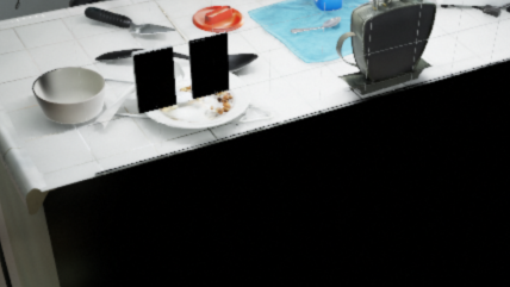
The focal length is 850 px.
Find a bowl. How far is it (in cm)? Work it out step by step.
Pixel: (54, 89)
Endpoints: (34, 95), (104, 95)
Size in the image = 104 - 34 = 70 px
Real size ≈ 13.6 cm
Distance from the camera = focal length * real size / size in the image = 850 * 13.6 / 70 = 165.1 cm
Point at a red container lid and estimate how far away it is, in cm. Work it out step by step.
Pixel: (236, 20)
Endpoints: (192, 19), (244, 19)
Size in the image = 244 - 192 = 52 px
Real size ≈ 11.9 cm
Distance from the camera = focal length * real size / size in the image = 850 * 11.9 / 52 = 194.5 cm
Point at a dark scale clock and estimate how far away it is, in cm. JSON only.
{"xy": [381, 73], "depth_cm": 177.3}
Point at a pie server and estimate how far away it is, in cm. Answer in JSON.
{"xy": [94, 13], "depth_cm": 190.8}
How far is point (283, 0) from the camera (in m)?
2.086
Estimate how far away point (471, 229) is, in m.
2.292
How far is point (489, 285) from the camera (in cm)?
252.1
